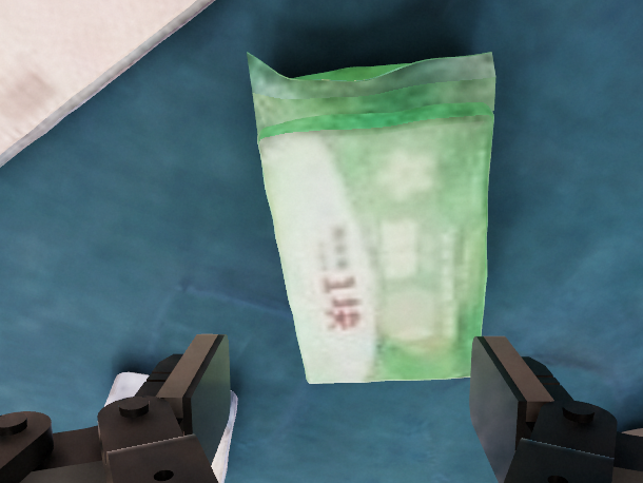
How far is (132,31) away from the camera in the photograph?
0.184 meters

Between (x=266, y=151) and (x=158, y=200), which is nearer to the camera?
(x=266, y=151)

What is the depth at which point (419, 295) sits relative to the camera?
21.5cm

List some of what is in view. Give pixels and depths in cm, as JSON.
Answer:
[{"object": "green rectangular pack", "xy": [383, 188], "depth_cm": 18.8}]

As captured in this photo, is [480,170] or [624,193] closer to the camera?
[480,170]

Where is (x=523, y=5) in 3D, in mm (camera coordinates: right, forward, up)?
(61, 193, 72)

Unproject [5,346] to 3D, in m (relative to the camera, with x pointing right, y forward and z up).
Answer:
(-0.148, 0.299, -0.049)

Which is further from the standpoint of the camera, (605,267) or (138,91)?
(605,267)

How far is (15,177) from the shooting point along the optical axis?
239 millimetres

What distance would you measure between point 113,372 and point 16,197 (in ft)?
0.341

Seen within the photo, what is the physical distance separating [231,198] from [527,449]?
173 millimetres

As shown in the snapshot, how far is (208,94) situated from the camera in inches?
8.46

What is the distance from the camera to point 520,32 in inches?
7.81

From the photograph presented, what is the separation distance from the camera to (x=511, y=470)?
0.081 metres

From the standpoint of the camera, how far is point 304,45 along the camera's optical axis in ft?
0.667

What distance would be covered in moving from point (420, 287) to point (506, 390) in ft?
0.303

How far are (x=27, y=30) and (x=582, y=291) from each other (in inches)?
8.90

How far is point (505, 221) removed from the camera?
0.245 m
